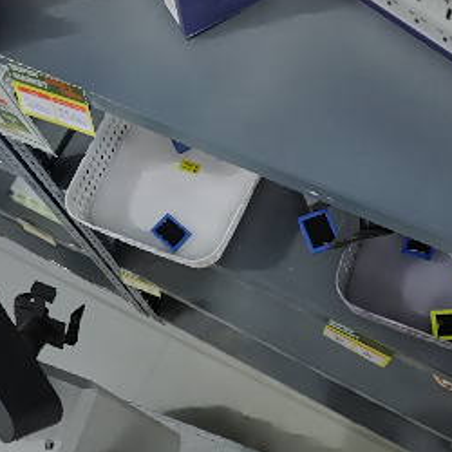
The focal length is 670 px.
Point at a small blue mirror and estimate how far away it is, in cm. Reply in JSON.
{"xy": [324, 230], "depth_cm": 88.3}
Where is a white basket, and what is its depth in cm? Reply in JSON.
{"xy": [122, 196], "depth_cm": 108.3}
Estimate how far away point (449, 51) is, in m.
0.605
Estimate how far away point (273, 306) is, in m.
1.374
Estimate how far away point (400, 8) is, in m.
0.614
